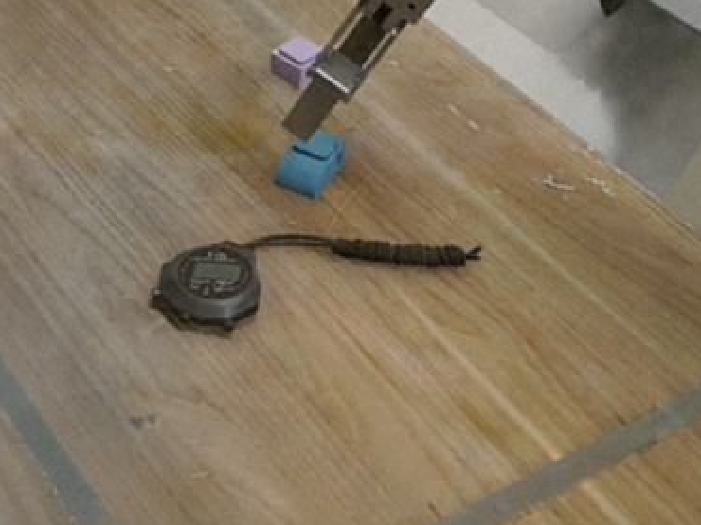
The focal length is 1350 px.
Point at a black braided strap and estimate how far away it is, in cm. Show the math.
Location: (448, 256)
Edge pixels: (331, 248), (479, 259)
Size in the image = sqrt((479 - 331)^2 + (259 - 248)^2) = 148 px
True size ≈ 9.4 cm
Distance from the camera = focal length * true size / size in the image = 1350 * 9.4 / 148 = 85.7 cm
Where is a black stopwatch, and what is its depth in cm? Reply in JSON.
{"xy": [226, 285], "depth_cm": 83.3}
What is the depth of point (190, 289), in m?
0.830
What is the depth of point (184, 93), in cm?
102.1
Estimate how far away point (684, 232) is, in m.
0.915
